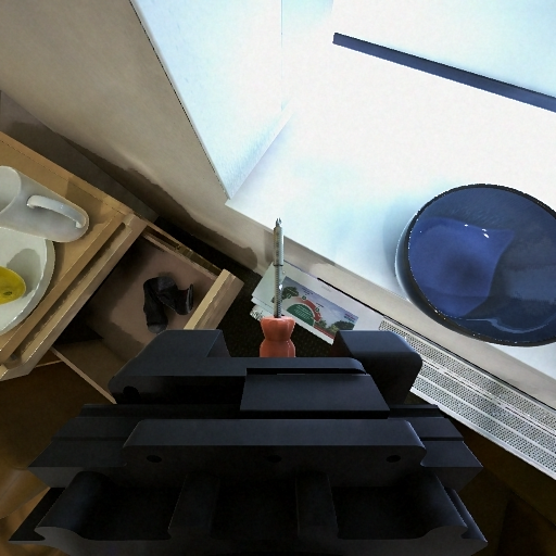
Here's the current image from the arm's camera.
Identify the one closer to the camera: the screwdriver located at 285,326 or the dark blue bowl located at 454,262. The screwdriver.
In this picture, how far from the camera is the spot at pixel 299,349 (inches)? 36.9 inches.
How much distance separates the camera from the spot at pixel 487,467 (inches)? 23.7 inches.
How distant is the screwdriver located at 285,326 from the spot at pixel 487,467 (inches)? 43.6 inches.
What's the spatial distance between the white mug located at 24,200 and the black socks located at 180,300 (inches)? 11.6 inches.
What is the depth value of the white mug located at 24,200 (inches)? 9.6 inches.
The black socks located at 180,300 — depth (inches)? 17.8 inches.
